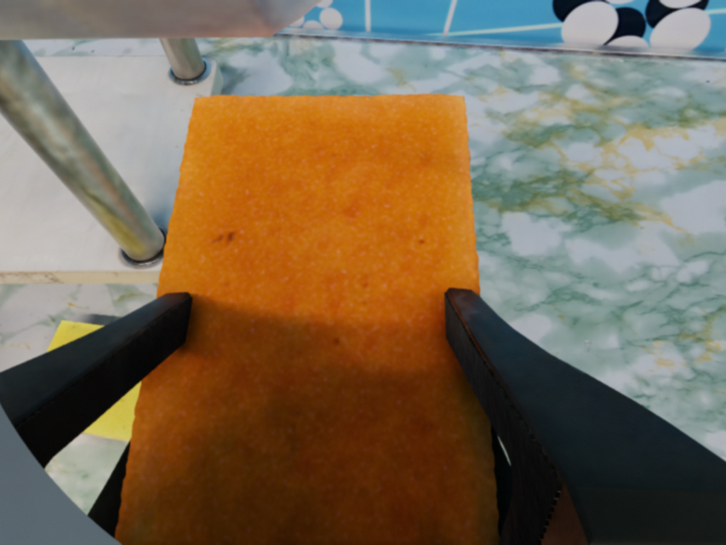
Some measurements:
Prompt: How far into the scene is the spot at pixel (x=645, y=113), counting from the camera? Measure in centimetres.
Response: The spot at pixel (x=645, y=113) sits about 45.5 cm away.

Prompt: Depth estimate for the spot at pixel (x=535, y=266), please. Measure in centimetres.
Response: The depth is 38.3 cm.

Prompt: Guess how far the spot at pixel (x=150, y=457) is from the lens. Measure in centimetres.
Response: I'd say 9.6 cm.

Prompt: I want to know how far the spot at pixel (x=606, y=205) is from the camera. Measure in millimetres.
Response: 408 mm, roughly.

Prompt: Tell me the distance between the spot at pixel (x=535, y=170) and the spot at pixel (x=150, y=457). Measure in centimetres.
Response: I get 40.0 cm.

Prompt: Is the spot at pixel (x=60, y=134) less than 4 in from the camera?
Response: nope

